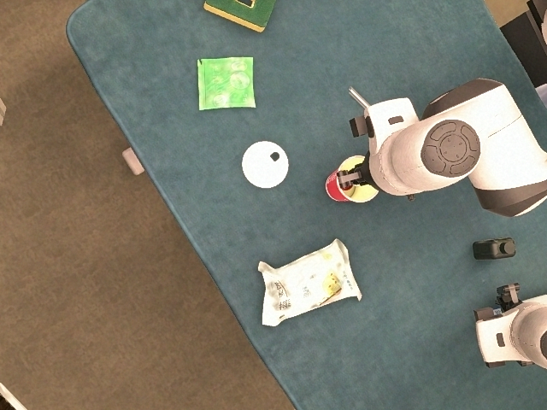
larger camera distance the white snack bag at (332,280) or pixel (404,155) - The white snack bag at (332,280)
farther from lens, pixel (375,120) or the black bottle at (492,248) - The black bottle at (492,248)
camera range to the green packet at (236,78) - 1.34 m
3D dist pixel (404,155) to the green packet at (236,78) - 0.47 m
pixel (137,162) depth estimate - 2.00 m
pixel (326,190) camera depth - 1.36 m
line length the white snack bag at (332,280) to the black bottle at (492,248) - 0.28 m
pixel (206,59) distance to camera - 1.34 m
